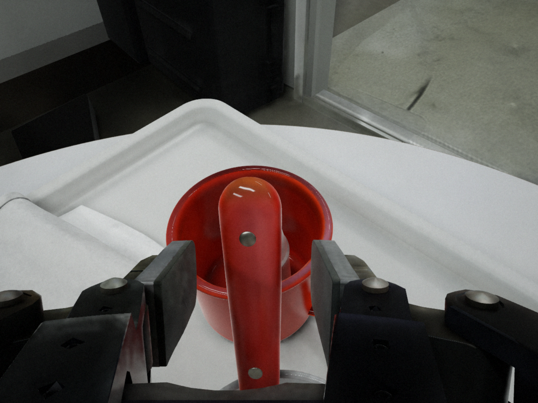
Question: What's the forward offset of the surface at (61, 203) from the fingertips along the tool axis? In inches, please. Format: JSON
Answer: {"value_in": 7.9}

Question: how far to the surface at (289, 193) from the fingertips
In inches, please. Format: JSON
Answer: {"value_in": 4.8}

Question: How should the TCP move, along its own three axes, to reach the surface at (290, 129)? In inches, please. Format: JSON Count right and up and forward as positive.
Answer: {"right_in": 1.1, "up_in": 1.8, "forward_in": 11.5}

Question: I need to line up with the surface at (61, 203). How far sideways? In inches, please. Format: JSON Use signs: + is right.
Answer: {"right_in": -6.6}

